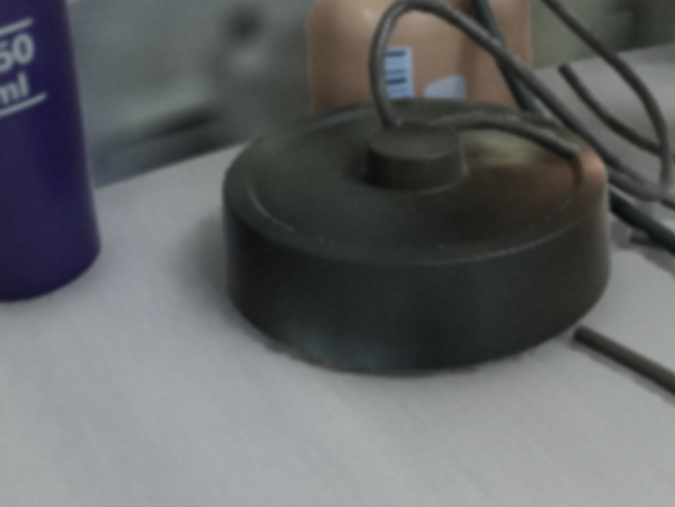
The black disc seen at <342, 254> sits 24.1cm from the camera.
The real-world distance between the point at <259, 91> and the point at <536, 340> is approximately 22.8cm.
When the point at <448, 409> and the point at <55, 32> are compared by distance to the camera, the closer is the point at <448, 409>.
